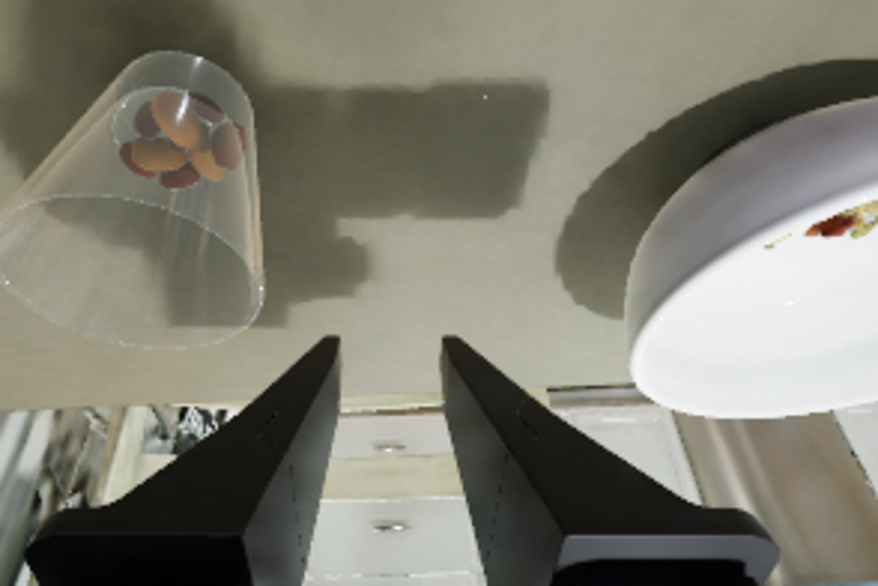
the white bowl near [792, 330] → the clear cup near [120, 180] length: 12.1 inches.
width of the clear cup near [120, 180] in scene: 2.8 inches.
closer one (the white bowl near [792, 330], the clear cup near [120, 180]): The clear cup.
